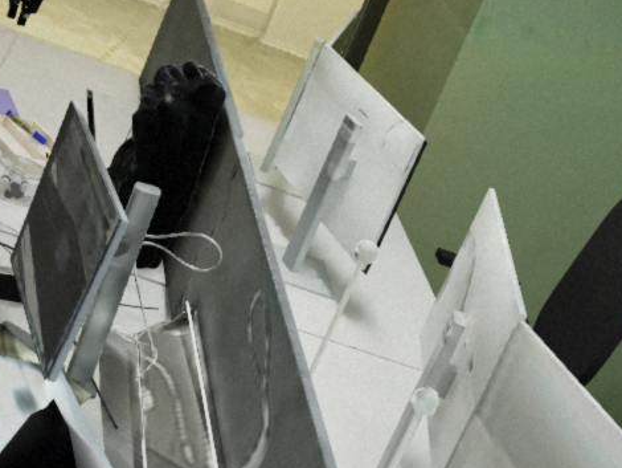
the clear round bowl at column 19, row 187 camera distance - 4.16 meters
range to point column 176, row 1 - 5.31 meters
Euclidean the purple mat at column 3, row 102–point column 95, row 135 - 0.27 meters
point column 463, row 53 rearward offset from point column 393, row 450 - 2.44 meters
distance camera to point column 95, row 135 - 4.86 meters
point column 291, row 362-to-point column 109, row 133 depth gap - 1.98 meters
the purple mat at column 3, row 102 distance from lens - 4.79 meters
